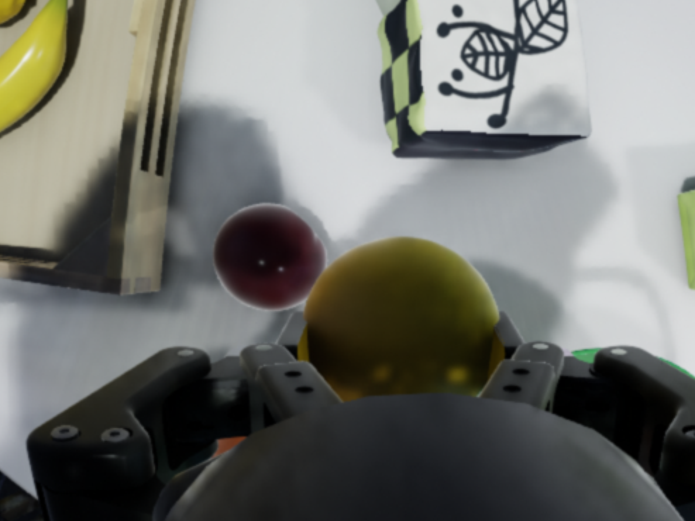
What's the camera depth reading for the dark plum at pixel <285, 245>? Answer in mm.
Looks like 299 mm.
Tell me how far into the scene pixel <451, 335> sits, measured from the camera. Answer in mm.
Roughly 170 mm.
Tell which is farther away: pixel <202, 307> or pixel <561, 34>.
Pixel <202, 307> is further away.
